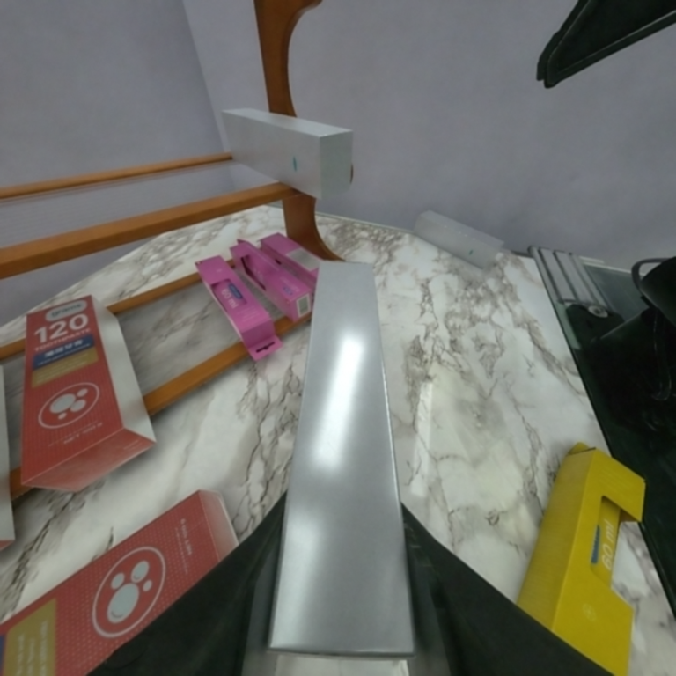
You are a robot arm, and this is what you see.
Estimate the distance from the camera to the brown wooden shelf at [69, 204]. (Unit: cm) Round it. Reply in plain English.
The brown wooden shelf at [69, 204] appears at a camera distance of 18 centimetres.
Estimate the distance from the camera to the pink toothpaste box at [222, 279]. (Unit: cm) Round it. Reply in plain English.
The pink toothpaste box at [222, 279] appears at a camera distance of 29 centimetres.
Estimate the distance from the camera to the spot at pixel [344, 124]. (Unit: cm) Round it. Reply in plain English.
The spot at pixel [344, 124] appears at a camera distance of 44 centimetres.
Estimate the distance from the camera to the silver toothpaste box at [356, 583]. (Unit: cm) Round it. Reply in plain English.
The silver toothpaste box at [356, 583] appears at a camera distance of 6 centimetres.
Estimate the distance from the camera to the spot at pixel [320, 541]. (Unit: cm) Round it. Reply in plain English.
The spot at pixel [320, 541] appears at a camera distance of 7 centimetres.
